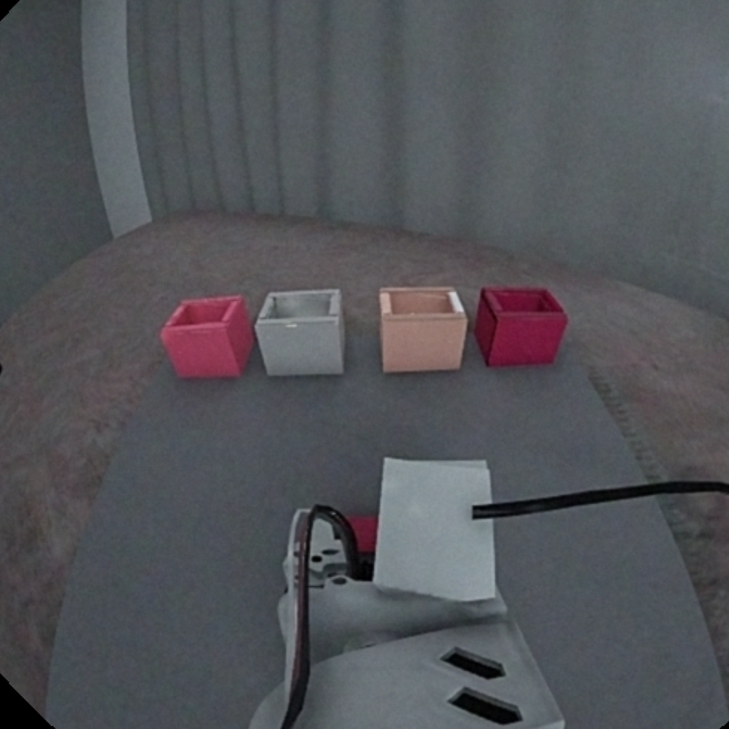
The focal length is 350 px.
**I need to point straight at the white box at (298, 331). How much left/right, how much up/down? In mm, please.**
Left: 55 millimeters and up: 106 millimeters

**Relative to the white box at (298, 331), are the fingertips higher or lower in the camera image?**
Lower

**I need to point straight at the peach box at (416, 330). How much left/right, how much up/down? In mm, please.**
Right: 30 millimeters and up: 108 millimeters

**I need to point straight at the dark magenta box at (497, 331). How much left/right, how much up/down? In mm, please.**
Right: 92 millimeters and up: 107 millimeters

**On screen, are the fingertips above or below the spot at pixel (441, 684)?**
Above

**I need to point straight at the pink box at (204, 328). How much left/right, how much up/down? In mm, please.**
Left: 129 millimeters and up: 109 millimeters

